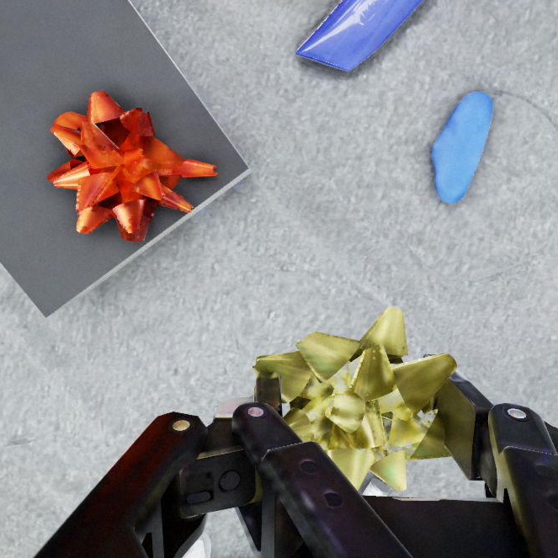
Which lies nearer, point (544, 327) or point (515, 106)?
point (515, 106)

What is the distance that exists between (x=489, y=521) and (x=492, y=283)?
0.228m

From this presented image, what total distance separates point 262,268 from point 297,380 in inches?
5.67

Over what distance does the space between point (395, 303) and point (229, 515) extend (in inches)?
7.34

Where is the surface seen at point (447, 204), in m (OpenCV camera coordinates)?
(0.103, -0.046, 0.277)

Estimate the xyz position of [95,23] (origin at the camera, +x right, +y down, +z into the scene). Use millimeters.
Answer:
(-85, -119, 193)

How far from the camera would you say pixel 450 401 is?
144mm

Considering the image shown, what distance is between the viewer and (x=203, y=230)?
0.909ft

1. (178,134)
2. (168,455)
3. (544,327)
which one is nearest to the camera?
(168,455)

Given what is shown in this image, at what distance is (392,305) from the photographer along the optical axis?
29.3 centimetres

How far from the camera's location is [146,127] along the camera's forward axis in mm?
185

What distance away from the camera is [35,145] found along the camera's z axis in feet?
0.673

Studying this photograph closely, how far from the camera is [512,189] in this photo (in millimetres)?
276

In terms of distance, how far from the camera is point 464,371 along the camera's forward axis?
0.995ft

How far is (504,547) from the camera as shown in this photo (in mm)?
82

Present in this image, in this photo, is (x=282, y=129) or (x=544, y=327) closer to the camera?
(x=282, y=129)

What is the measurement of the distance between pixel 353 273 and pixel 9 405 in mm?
245
